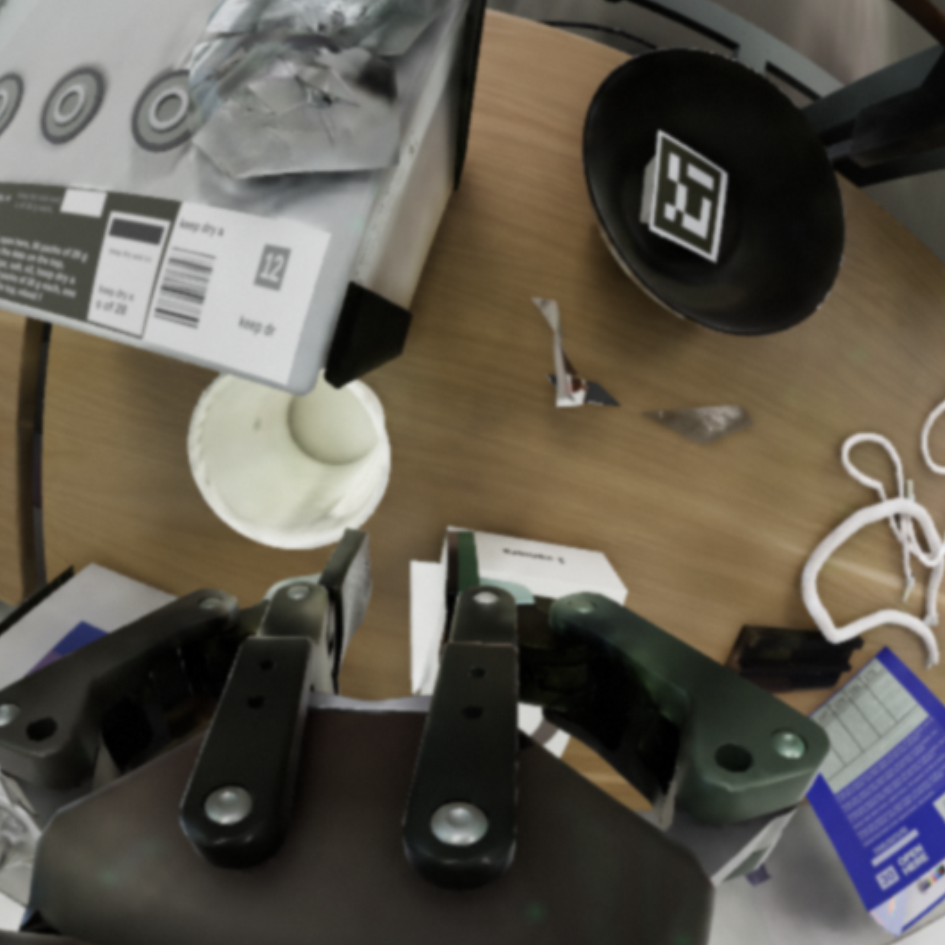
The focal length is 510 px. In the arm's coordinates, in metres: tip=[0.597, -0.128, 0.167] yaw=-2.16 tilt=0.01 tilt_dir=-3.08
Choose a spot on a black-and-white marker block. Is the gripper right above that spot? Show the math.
Black-and-white marker block: at (696, 184)
Going straight down, the gripper lands at: (429, 437)
Error right in the image ≈ 0.164 m
Error up in the image ≈ 0.169 m
Image right, in the arm's axes = (cos(yaw), sin(yaw)) = (cos(-2.16), sin(-2.16)) = (-0.556, -0.831)
Image up, in the arm's axes = (-sin(yaw), cos(yaw)) = (0.831, -0.556)
Move = error right · image right + error up · image up = 0.164 · (-0.556, -0.831) + 0.169 · (0.831, -0.556) = (0.049, -0.230) m
New position = tip + move = (0.597, -0.128) + (0.049, -0.230) = (0.646, -0.358) m
Distance to move = √(0.049² + (-0.230)²) = 0.235 m
Lined up (within 0.02 m)? 0.235 ≥ 0.02, so no
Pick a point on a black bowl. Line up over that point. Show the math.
Black bowl: at (746, 293)
Going straight down, the gripper lands at: (429, 437)
Error right in the image ≈ 0.200 m
Error up in the image ≈ 0.102 m
Image right, in the arm's axes = (cos(yaw), sin(yaw)) = (cos(-2.16), sin(-2.16)) = (-0.556, -0.831)
Image up, in the arm's axes = (-sin(yaw), cos(yaw)) = (0.831, -0.556)
Move = error right · image right + error up · image up = 0.200 · (-0.556, -0.831) + 0.102 · (0.831, -0.556) = (-0.026, -0.223) m
New position = tip + move = (0.597, -0.128) + (-0.026, -0.223) = (0.571, -0.351) m
Distance to move = √((-0.026)² + (-0.223)²) = 0.225 m
Lined up before moving (within 0.02 m)? 0.225 ≥ 0.02, so no
